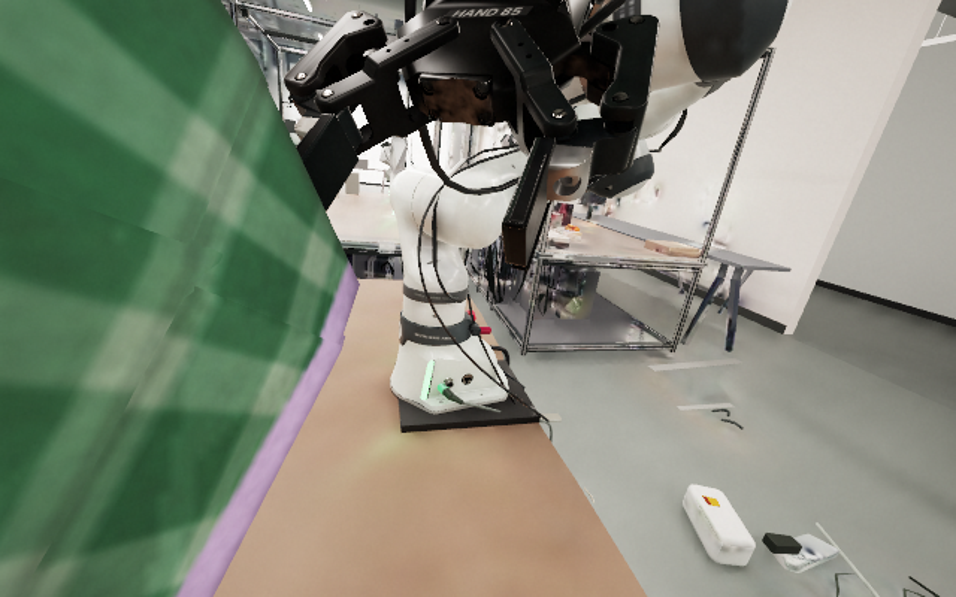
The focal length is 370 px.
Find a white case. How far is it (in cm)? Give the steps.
Position in the image: (735, 541)
Edges: (699, 537), (736, 513)
Span in the image = sqrt((736 - 699)**2 + (537 - 513)**2) = 44 px
True span ~ 15.4 cm
Distance from the camera = focal length * true span / span in the image = 370 * 15.4 / 44 = 129.5 cm
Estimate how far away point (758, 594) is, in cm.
116.0
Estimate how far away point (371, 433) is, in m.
0.600
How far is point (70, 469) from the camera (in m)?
0.062
